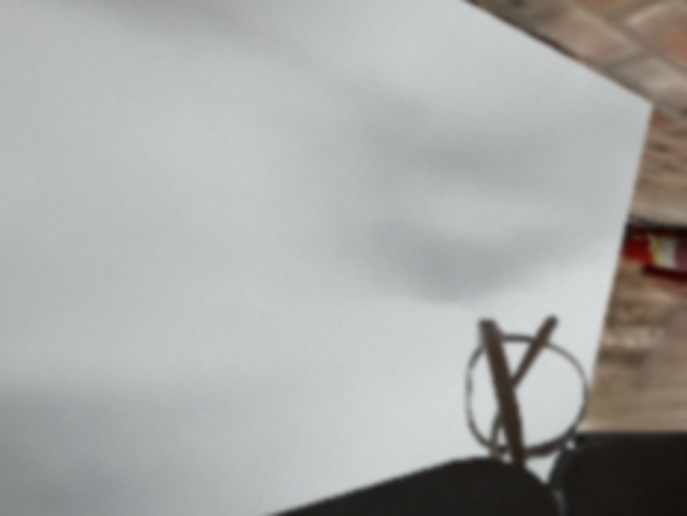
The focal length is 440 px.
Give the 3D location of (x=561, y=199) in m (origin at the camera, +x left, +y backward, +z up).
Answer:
(-0.211, -0.367, 0.056)

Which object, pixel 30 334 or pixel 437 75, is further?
pixel 437 75

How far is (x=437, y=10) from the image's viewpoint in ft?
1.052

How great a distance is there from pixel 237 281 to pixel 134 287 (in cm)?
5.2

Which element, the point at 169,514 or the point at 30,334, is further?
the point at 169,514

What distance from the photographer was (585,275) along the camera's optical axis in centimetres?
38.6

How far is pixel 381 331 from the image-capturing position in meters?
0.342

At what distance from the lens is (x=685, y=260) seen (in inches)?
44.89

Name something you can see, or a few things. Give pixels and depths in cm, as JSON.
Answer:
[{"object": "thin frame glasses", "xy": [511, 396], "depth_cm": 11.6}]

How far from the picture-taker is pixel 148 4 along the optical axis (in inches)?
11.38

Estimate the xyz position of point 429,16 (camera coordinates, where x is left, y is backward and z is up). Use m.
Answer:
(-0.073, -0.320, 0.168)

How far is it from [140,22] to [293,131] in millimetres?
85

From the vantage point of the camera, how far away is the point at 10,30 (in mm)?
280

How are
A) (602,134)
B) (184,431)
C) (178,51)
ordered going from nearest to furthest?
(178,51) < (184,431) < (602,134)

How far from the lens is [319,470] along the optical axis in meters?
0.346

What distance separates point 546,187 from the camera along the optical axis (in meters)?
0.361

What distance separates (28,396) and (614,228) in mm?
461

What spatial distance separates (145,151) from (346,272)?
0.426 ft
